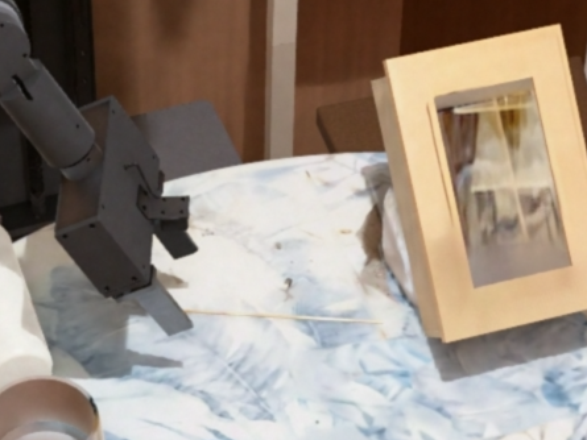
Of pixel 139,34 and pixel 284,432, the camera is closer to pixel 284,432.
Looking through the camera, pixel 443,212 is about 2.04 m away.
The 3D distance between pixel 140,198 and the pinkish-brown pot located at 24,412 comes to 0.21 m.
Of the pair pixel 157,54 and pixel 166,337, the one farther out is pixel 157,54.
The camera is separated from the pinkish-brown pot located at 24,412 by 2.01 m.
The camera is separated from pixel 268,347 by 2.12 m.
